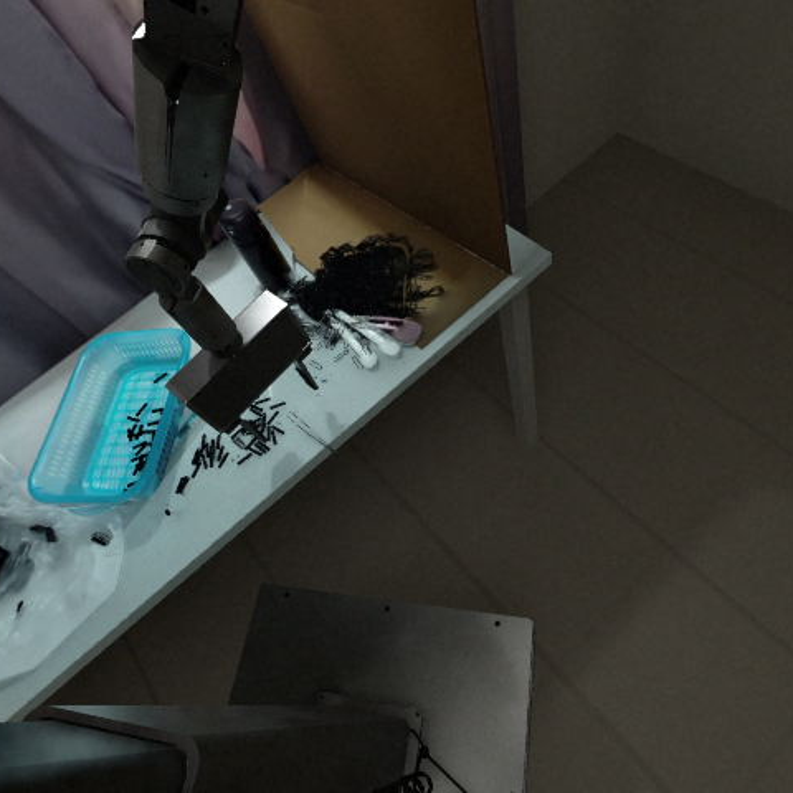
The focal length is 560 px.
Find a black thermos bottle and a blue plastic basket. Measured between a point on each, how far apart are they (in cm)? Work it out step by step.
Black thermos bottle: pixel (268, 258), depth ≈ 93.0 cm
Blue plastic basket: pixel (86, 413), depth ≈ 91.0 cm
Gap in the image plane ≈ 38.7 cm
Depth gap = 93.0 - 91.0 = 2.0 cm
Total distance = sqrt(gap in the image plane^2 + depth gap^2) = sqrt(38.7^2 + 2.0^2) = 38.8 cm
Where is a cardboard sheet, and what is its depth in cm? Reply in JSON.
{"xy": [385, 98], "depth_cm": 79.4}
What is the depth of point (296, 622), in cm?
104.2
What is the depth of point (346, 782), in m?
0.64
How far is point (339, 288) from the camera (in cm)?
92.3
